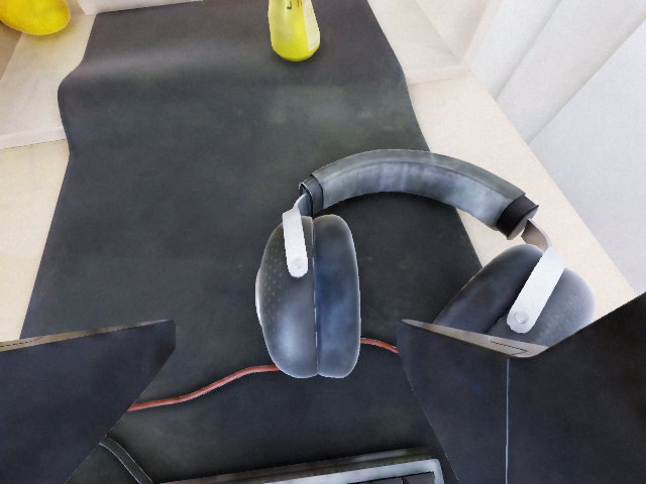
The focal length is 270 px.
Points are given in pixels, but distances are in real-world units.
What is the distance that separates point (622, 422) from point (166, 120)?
38.9 cm

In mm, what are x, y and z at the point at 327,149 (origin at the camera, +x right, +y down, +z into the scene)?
(5, -105, 302)

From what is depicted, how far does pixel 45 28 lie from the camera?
36.3 centimetres

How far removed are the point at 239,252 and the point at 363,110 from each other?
223mm

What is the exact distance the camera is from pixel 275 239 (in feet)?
0.510

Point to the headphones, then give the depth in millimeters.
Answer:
[527, 290], 132 millimeters

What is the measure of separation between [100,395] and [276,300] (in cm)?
7.8

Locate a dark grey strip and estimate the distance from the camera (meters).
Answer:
[112,448], 0.180 meters

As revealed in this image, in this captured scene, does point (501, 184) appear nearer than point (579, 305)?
No

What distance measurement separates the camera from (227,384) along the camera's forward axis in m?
0.205

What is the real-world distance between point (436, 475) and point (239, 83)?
0.405 metres

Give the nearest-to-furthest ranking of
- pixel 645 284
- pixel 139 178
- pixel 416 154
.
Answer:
1. pixel 416 154
2. pixel 139 178
3. pixel 645 284

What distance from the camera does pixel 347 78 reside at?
32.7 centimetres

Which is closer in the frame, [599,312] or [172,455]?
[172,455]

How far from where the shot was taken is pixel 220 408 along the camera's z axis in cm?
19.8

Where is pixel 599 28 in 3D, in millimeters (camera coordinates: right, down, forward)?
(549, -425, 527)

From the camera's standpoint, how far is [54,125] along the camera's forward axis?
302mm

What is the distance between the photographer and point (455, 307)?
0.478 feet

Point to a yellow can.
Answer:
[302, 36]

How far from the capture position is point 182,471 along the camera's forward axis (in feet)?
0.600
